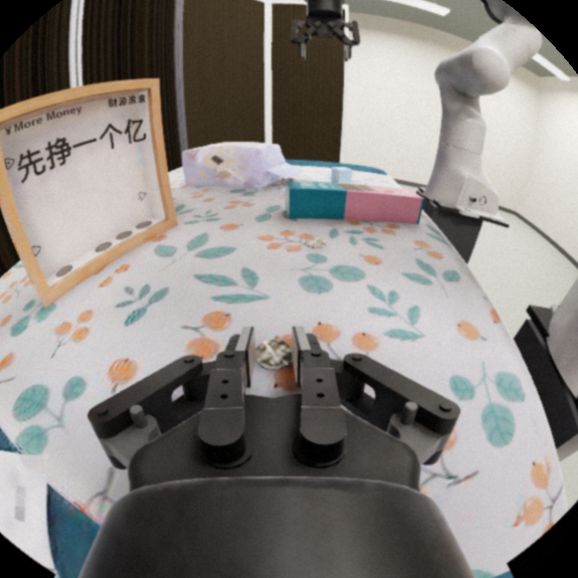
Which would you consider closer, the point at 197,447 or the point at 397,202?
the point at 197,447

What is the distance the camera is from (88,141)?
184mm

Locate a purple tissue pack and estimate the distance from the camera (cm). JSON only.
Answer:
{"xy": [250, 164], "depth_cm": 46.6}

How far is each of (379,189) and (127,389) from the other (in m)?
0.391

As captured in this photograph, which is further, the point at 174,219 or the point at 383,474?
the point at 174,219

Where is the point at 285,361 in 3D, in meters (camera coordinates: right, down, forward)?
(-0.002, 0.046, 0.157)

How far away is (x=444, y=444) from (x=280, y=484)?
0.077 m

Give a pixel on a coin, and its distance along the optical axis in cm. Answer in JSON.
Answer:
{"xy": [264, 354], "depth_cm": 16.1}

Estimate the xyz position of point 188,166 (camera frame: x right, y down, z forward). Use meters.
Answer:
(-0.230, -0.286, 0.513)

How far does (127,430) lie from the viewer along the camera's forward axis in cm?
6.6

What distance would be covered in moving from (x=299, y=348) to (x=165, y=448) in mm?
81

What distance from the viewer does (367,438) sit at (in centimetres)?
6.3

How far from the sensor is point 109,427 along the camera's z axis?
0.197 ft

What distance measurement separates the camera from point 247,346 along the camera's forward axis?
12.6cm

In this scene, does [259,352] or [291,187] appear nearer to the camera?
[259,352]

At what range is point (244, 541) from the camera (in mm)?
17

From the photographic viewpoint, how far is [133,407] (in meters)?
0.069

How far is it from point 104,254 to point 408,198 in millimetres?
421

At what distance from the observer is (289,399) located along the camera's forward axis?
0.084 meters
